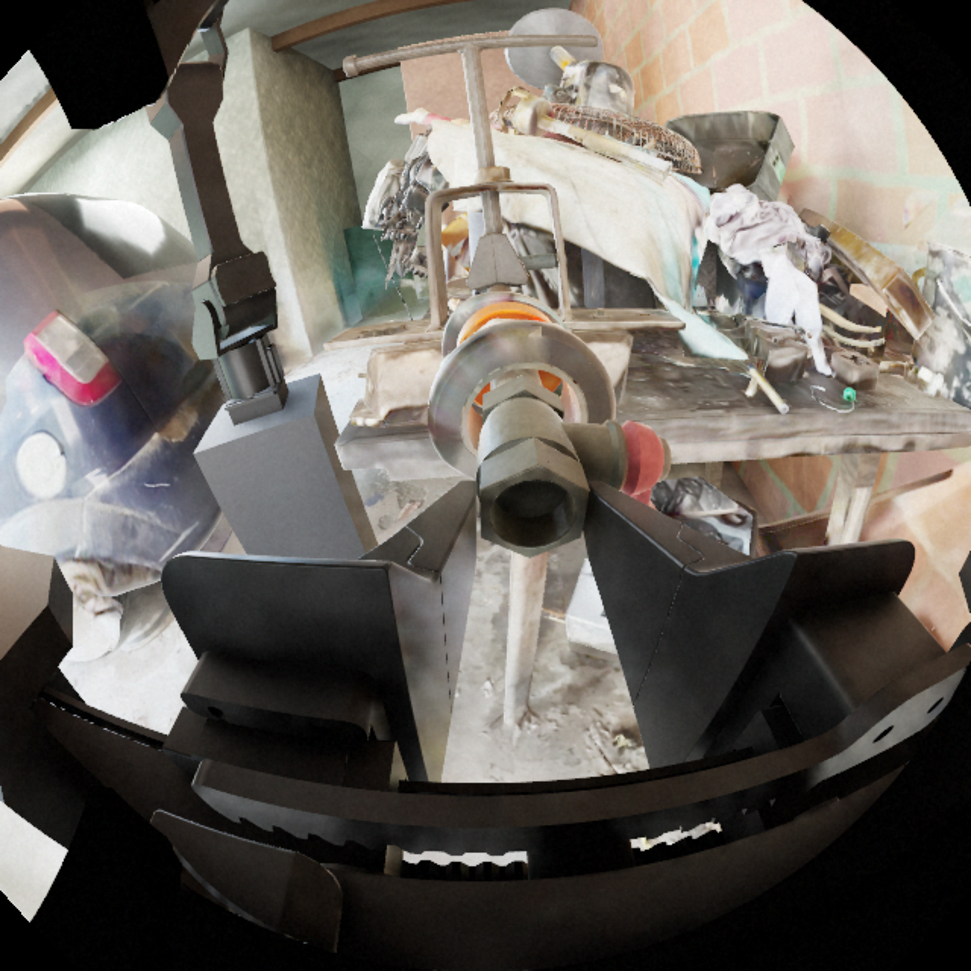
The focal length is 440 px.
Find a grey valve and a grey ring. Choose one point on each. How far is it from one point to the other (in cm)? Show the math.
Grey valve: at (519, 436), depth ~ 10.7 cm
Grey ring: at (581, 407), depth ~ 16.9 cm
Gap across the image ~ 3.5 cm
Depth gap = 16.9 - 10.7 = 6.2 cm
Total distance = sqrt(gap across the image**2 + depth gap**2) = sqrt(3.5**2 + 6.2**2) = 7.1 cm
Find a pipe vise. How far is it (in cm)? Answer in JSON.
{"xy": [396, 375], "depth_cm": 31.7}
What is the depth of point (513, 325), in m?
0.152
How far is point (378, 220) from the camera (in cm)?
61.1
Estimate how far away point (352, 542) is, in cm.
49.8
